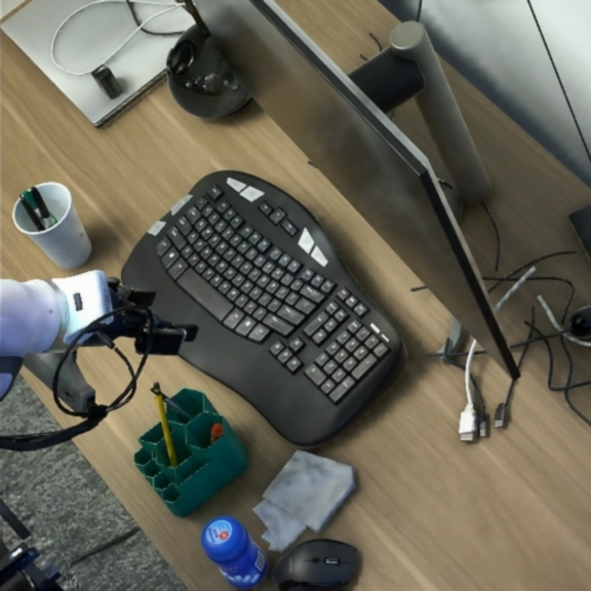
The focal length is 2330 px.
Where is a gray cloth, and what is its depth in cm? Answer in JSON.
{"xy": [285, 505], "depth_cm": 296.2}
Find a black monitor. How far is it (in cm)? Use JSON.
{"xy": [361, 130], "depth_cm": 266.4}
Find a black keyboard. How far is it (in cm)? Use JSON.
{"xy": [289, 277], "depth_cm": 311.3}
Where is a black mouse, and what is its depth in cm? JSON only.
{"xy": [302, 569], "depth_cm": 286.3}
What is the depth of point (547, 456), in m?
2.894
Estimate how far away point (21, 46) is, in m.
3.584
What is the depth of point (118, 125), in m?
3.449
